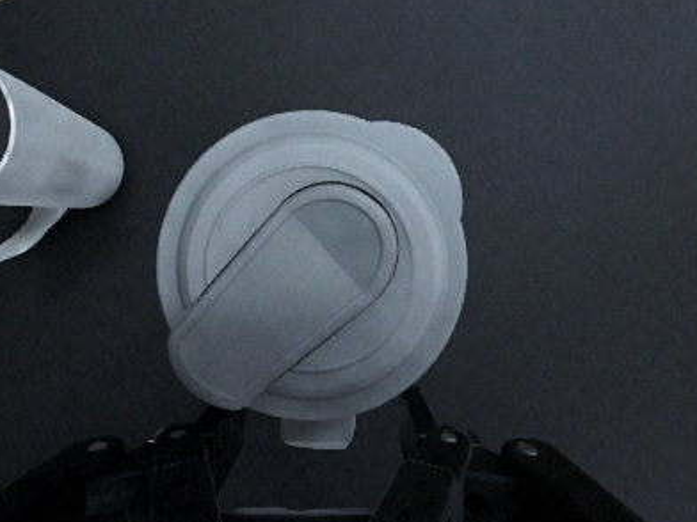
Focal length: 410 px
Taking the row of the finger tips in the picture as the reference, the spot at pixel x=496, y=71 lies above it.
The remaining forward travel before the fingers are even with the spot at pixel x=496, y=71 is 193 mm.
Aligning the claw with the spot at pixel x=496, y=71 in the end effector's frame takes 138 mm right and 201 mm up.
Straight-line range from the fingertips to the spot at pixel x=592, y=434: 314 mm.
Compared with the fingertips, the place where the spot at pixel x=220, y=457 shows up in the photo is lower.
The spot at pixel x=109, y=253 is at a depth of 343 mm.
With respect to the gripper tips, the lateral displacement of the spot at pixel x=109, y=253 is 189 mm left.
